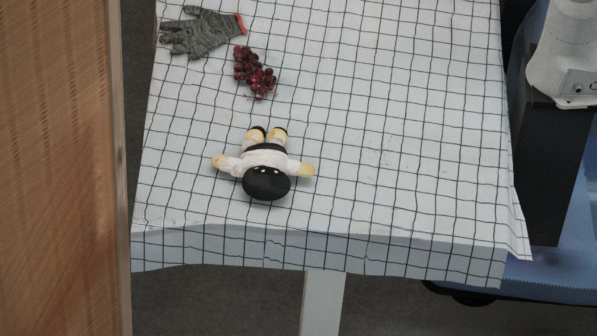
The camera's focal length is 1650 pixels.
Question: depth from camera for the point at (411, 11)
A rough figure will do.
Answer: about 347 centimeters

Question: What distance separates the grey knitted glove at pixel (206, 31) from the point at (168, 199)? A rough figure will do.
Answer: about 45 centimeters

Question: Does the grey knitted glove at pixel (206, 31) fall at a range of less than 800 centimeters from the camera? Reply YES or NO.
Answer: YES

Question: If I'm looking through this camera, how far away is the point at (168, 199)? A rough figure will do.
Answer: about 307 centimeters

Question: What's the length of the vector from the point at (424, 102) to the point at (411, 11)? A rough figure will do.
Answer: about 27 centimeters

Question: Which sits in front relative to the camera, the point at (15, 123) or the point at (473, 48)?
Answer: the point at (15, 123)

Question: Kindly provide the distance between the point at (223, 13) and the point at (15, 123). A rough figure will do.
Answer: about 85 centimeters

